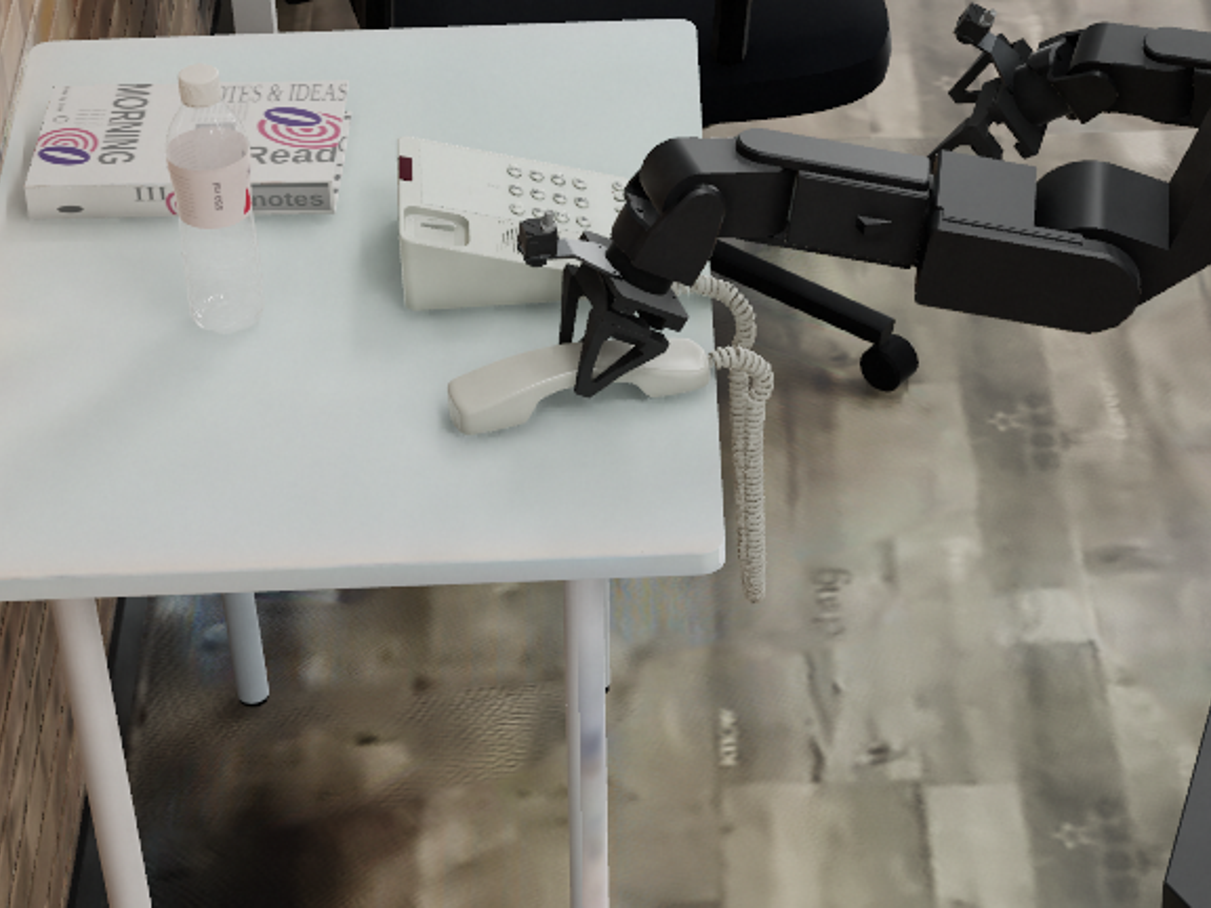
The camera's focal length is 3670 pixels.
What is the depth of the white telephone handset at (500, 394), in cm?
282.7
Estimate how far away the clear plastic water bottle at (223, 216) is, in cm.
295.6
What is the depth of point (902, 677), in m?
3.783
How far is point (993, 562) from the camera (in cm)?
393.9
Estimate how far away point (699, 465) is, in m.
2.802
